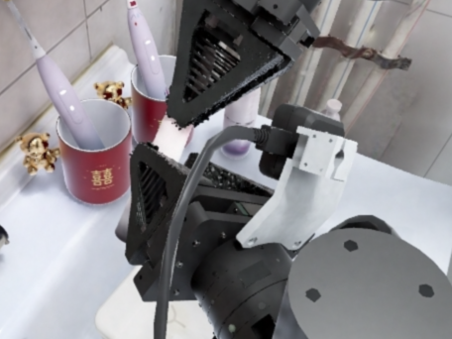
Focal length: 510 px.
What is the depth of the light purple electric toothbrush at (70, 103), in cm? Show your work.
True size ~ 2.6 cm
Endpoints: (57, 111), (79, 99)
Size in the image = sqrt((79 - 57)**2 + (111 - 99)**2) = 25 px
Depth = focal length * true size / size in the image = 510 * 2.6 / 25 = 53.0 cm
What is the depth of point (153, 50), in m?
0.594
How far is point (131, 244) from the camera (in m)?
0.296
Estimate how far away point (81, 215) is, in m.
0.598
